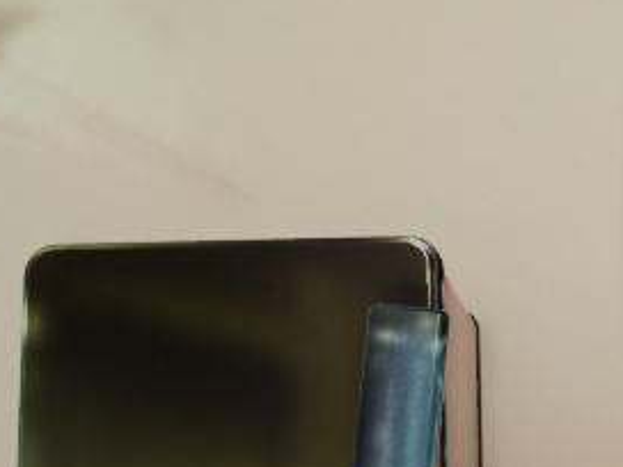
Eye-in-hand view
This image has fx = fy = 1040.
What's the camera depth reading for point (360, 429), in inches? Digits only.
Answer: 8.5
How far is point (280, 303) from where the picture was taken, in inches? Digits only.
Answer: 9.3
what depth is point (275, 378) at
In inches, please. Digits only.
Answer: 9.2
Calculate the distance from point (172, 342) to point (275, 378). In inches, please. Digits only.
Answer: 1.0
Judging from the image, how far is point (280, 303) from point (360, 429), in inches? Digits only.
Answer: 1.4
